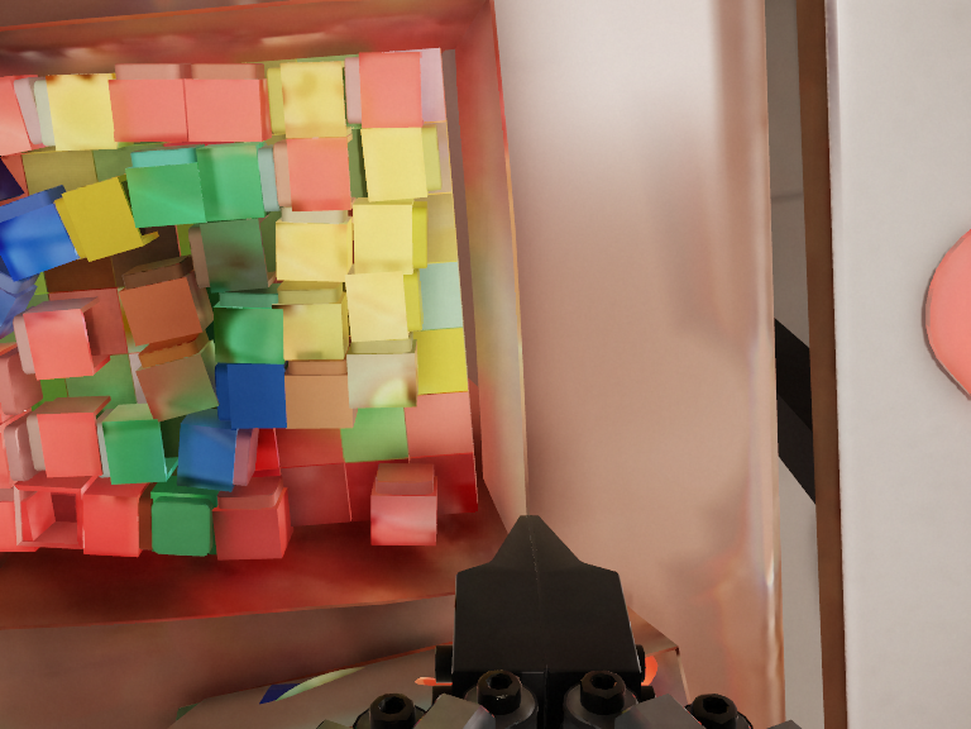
Wrist camera up/down from the gripper axis toward the red block at (301, 186): Up.
the yellow block at (407, 175) alignment move from the gripper's centerline: 1.0 inches left, then 2.2 inches up.
the point at (230, 697) gripper-relative location: 3.0 inches left, then 3.5 inches down, then 2.5 inches forward.
L/R of the block at (132, 433) w.r.t. gripper: Left.
left or right from the jaws to the red block at (301, 186): Left.
the point at (233, 175) lateral position vs fingertips: 2.4 inches left.
